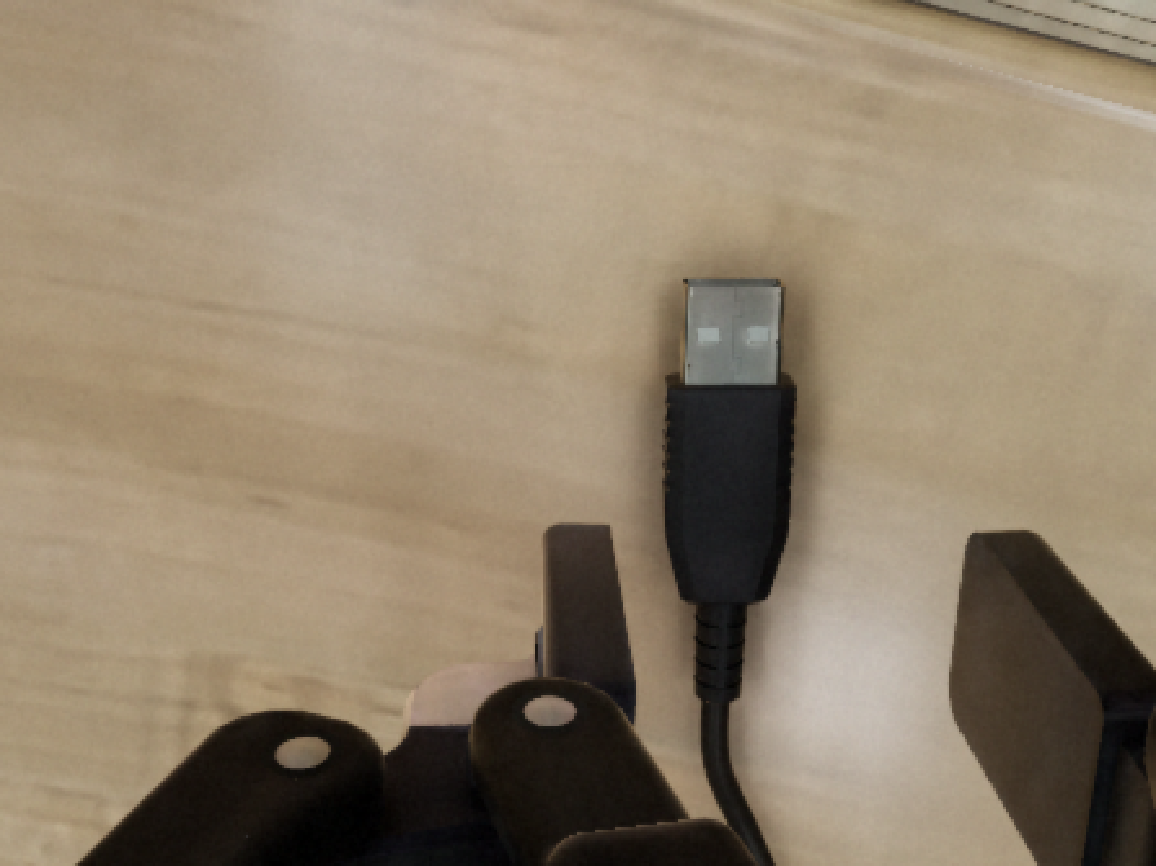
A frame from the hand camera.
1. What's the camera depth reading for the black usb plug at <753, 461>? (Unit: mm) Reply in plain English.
The black usb plug at <753, 461> is at a depth of 197mm.
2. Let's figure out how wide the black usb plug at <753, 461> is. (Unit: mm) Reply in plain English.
In reality, the black usb plug at <753, 461> is 16mm wide.
